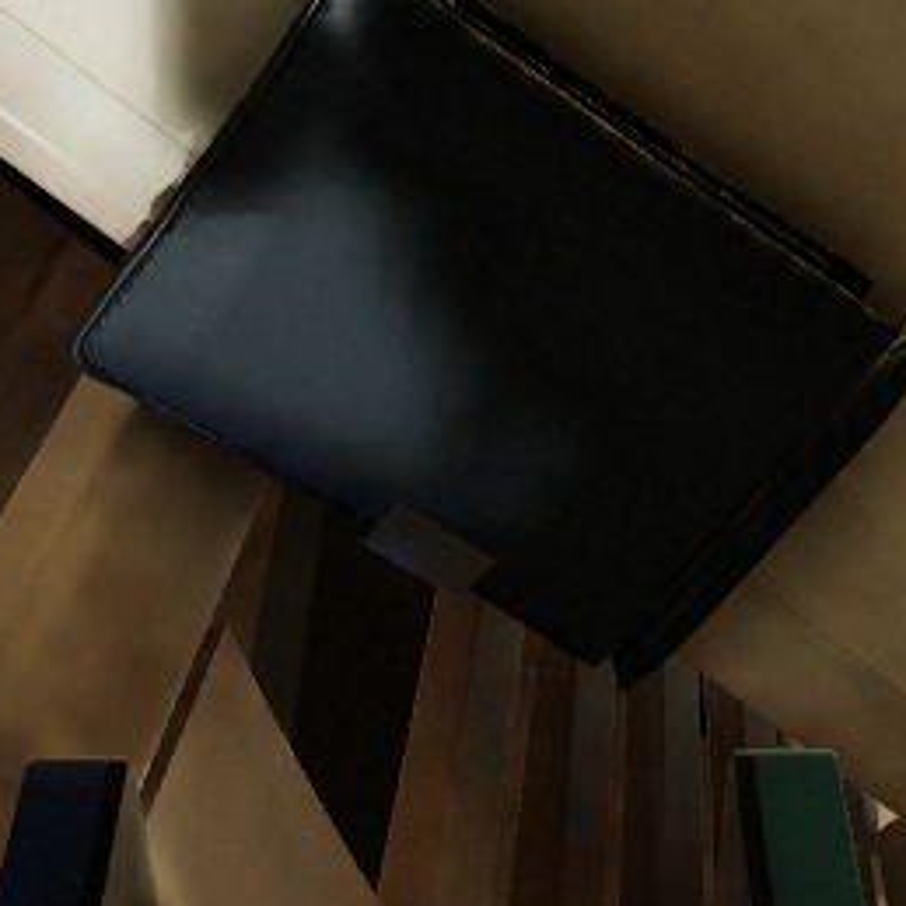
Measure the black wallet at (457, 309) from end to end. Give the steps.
Actual span ≈ 11.5 cm
Opposite edges: (214, 139), (779, 534)
Apparent span = √((779 - 214)² + (534 - 139)²) = 689 px
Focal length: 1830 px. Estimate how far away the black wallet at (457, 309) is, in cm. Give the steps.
Distance from the camera = focal length × actual span / apparent span = 1830 × 11.5 / 689 = 30.5 cm
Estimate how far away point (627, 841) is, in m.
0.479
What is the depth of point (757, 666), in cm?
35.1
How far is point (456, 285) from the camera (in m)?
0.284
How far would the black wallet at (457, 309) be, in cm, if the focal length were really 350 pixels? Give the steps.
Distance from the camera = focal length × actual span / apparent span = 350 × 11.5 / 689 = 5.8 cm
